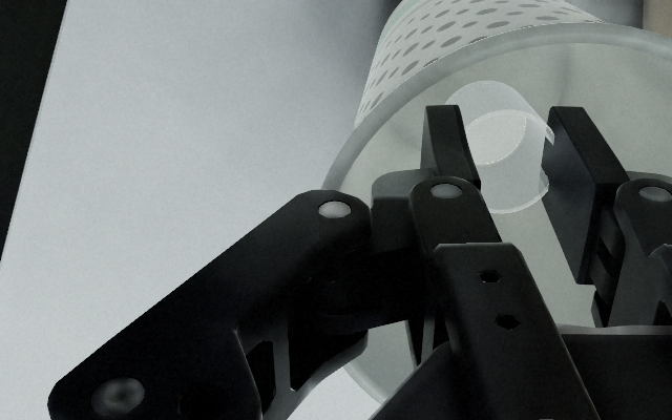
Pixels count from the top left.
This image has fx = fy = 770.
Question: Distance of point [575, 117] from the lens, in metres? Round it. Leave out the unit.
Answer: 0.16

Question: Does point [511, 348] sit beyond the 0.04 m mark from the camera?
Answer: yes

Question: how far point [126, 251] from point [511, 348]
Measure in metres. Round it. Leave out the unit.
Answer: 0.21

